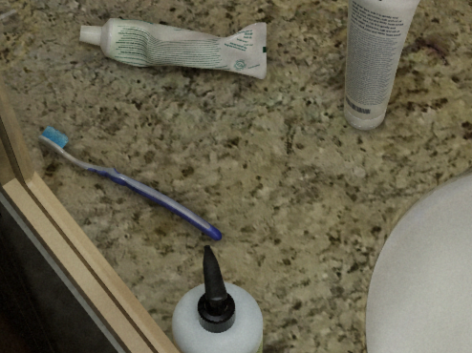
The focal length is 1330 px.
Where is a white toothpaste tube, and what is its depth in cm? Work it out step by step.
Pixel: (191, 45)
Opposite edges: (100, 46), (265, 50)
Apparent size = sqrt((265 - 100)^2 + (50 - 46)^2) = 165 px
Real size ≈ 14.4 cm
Distance from the camera = focal length * real size / apparent size = 1330 * 14.4 / 165 = 116.1 cm
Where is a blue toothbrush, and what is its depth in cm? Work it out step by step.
Pixel: (48, 139)
Opposite edges: (43, 133), (220, 240)
Apparent size = sqrt((220 - 43)^2 + (240 - 133)^2) = 207 px
Real size ≈ 18.2 cm
Distance from the camera = focal length * real size / apparent size = 1330 * 18.2 / 207 = 116.9 cm
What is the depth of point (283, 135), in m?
1.161
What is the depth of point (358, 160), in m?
1.155
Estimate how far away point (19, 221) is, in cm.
100.8
